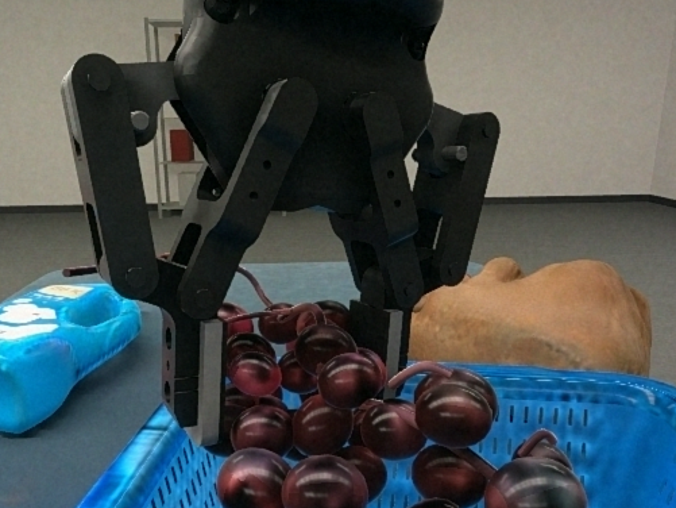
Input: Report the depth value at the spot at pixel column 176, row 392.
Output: 15.9 centimetres
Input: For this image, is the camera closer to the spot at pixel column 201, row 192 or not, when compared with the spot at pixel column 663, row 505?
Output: yes
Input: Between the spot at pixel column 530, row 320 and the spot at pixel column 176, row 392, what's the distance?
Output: 33.1 centimetres
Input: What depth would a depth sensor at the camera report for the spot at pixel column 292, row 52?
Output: 16.0 centimetres
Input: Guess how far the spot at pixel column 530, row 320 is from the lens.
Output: 43.3 centimetres
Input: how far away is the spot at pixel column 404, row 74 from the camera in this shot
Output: 18.0 centimetres
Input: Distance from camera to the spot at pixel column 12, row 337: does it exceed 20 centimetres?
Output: yes
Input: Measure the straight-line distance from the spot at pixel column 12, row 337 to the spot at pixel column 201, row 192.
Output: 35.3 centimetres
